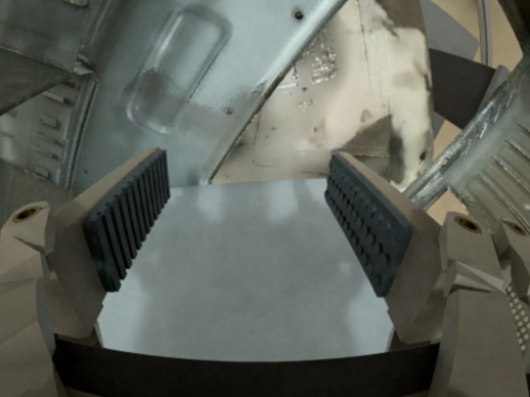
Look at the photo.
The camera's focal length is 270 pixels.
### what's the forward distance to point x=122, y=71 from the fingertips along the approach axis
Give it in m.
0.054 m from the fingertips.

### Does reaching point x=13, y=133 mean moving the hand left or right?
Left, that's it.

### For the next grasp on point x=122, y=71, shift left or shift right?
Left, judging by the image.

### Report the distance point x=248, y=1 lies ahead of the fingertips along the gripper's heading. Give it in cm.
Still 5.0 cm.

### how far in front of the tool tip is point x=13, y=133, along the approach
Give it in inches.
1.7 in more.

